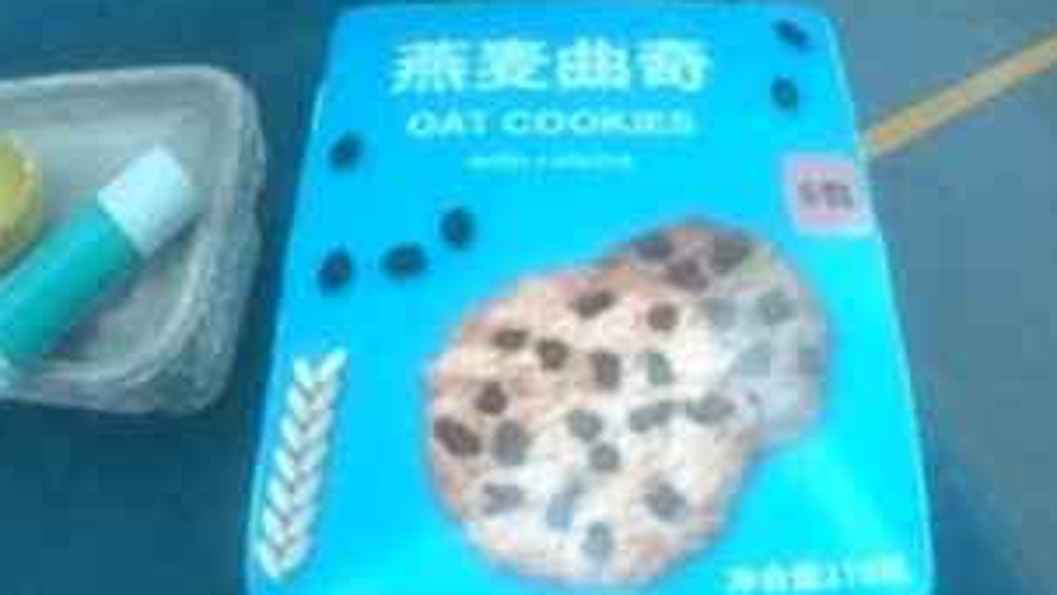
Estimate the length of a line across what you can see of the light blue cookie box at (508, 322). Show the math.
True span ≈ 13.1 cm
Endpoints: (280, 322), (895, 322)
Span in pixels = 895 - 280 = 615 px
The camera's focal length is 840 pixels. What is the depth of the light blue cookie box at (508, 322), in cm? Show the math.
Depth = focal length × true span / span in pixels = 840 × 13.1 / 615 = 17.9 cm
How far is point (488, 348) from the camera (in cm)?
16.8
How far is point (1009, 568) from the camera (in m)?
0.254
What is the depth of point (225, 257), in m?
0.245
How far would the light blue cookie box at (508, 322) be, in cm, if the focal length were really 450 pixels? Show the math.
Depth = focal length × true span / span in pixels = 450 × 13.1 / 615 = 9.6 cm
